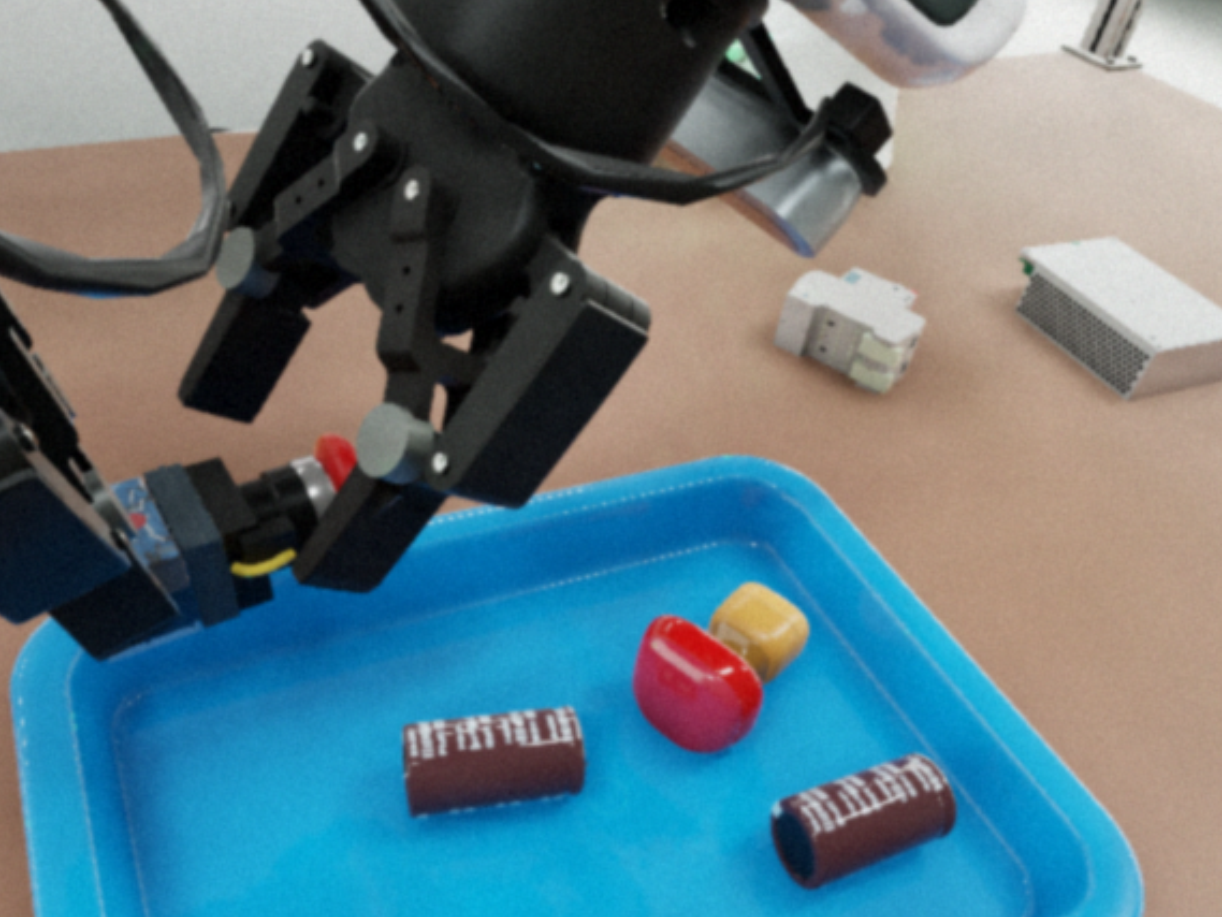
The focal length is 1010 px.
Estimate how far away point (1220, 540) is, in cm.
56.2
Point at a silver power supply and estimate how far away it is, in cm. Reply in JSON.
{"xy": [1162, 346], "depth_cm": 63.1}
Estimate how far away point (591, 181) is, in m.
0.215
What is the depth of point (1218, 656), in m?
0.493
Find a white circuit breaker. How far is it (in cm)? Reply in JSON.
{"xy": [821, 310], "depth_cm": 61.0}
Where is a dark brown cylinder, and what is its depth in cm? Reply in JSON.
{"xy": [501, 754], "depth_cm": 34.7}
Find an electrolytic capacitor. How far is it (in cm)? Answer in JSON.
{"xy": [825, 823], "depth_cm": 34.6}
